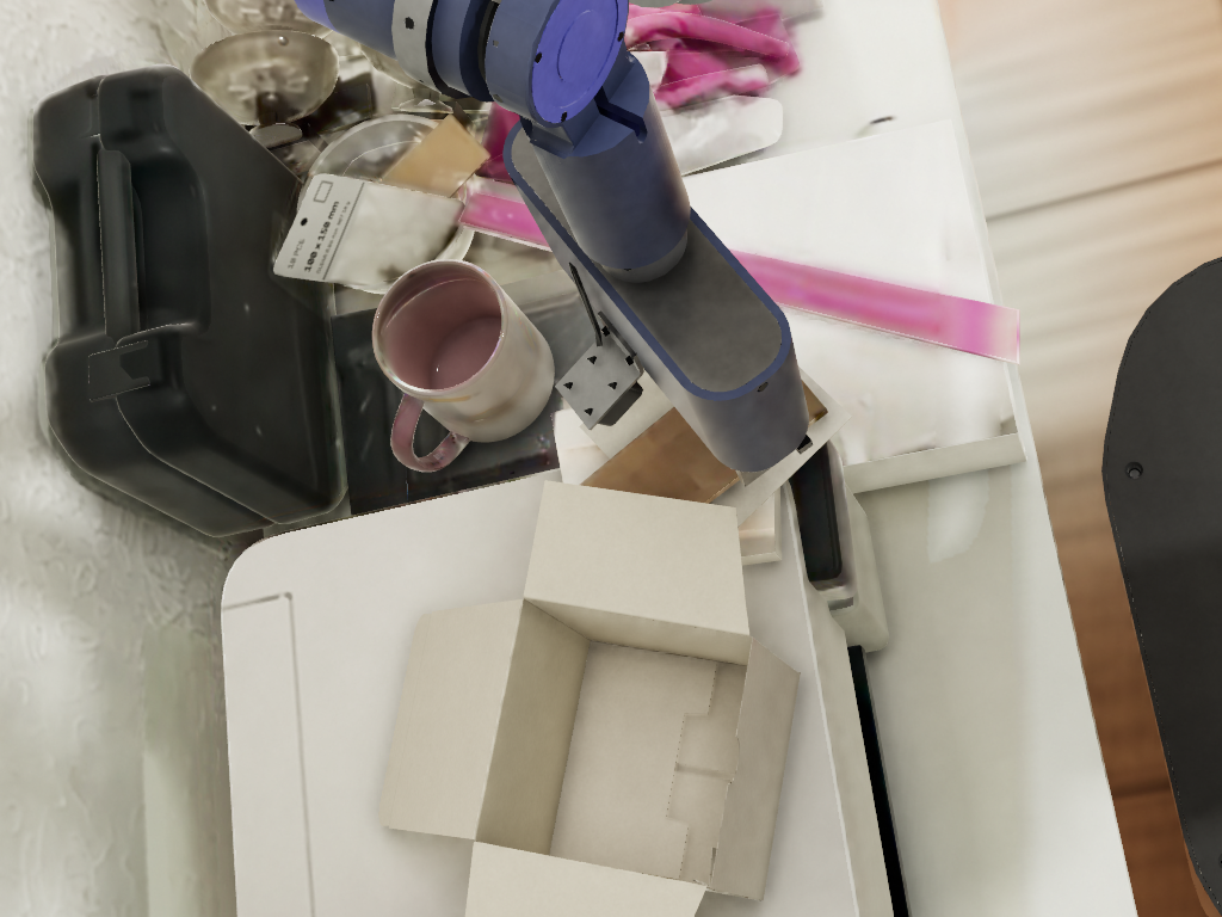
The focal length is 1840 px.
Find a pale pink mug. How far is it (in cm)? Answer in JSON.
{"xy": [464, 377], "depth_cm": 112.6}
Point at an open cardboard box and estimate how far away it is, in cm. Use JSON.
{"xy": [643, 671], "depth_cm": 91.3}
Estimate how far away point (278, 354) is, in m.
1.131
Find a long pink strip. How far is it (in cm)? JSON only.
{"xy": [998, 336], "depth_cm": 103.4}
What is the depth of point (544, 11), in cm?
57.5
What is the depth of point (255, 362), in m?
1.098
